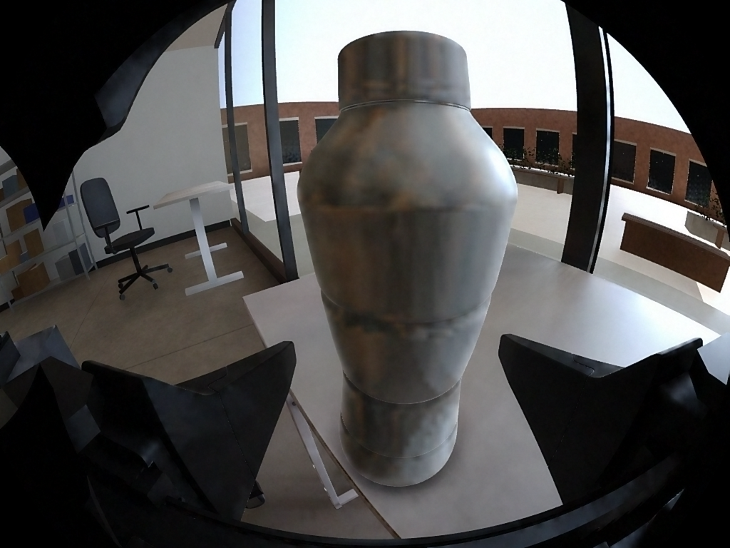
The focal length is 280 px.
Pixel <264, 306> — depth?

285 mm

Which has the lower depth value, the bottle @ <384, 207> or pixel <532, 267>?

The bottle @ <384, 207>

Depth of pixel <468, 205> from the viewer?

52 mm

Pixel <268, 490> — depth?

656 mm

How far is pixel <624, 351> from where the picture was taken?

170 mm

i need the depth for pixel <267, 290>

317 mm

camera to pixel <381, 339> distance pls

72 mm

